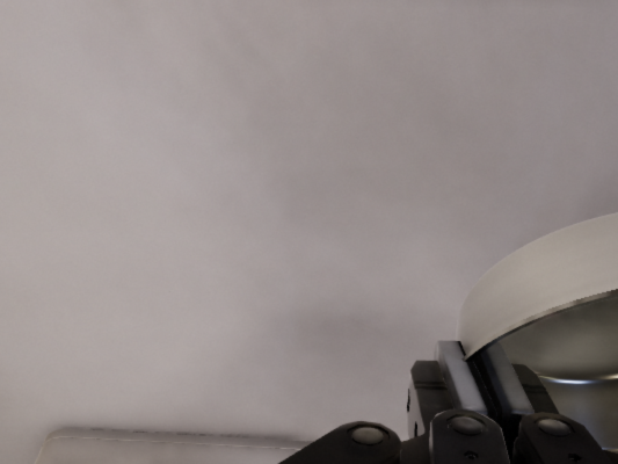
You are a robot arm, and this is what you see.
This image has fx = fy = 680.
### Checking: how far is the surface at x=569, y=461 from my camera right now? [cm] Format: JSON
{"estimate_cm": 11.1}

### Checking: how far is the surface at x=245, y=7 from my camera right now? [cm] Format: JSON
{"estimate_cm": 20.7}

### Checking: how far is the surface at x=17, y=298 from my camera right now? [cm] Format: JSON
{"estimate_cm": 29.2}

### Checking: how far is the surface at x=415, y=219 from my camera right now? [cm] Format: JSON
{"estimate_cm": 25.0}

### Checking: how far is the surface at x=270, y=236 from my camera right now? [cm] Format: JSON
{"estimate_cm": 26.0}

